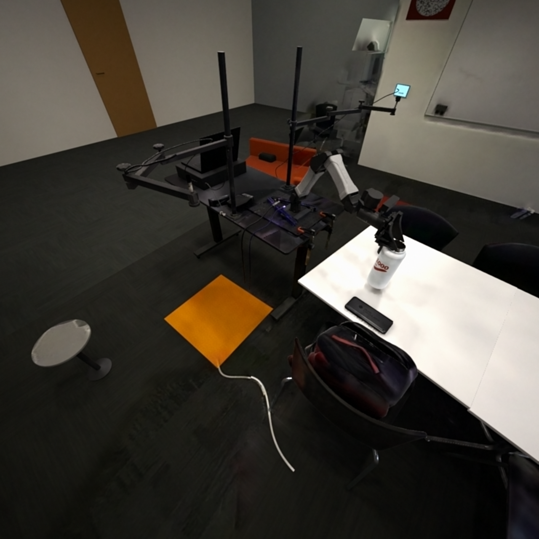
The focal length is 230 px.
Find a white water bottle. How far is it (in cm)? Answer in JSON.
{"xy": [381, 268], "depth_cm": 96.5}
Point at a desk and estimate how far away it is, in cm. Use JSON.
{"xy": [253, 186], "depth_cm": 165.0}
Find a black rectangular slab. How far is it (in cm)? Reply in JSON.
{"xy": [360, 313], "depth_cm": 98.9}
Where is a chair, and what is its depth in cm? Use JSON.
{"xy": [365, 426], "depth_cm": 73.5}
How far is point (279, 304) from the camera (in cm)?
192.3
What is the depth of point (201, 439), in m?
1.28
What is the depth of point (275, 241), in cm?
122.7
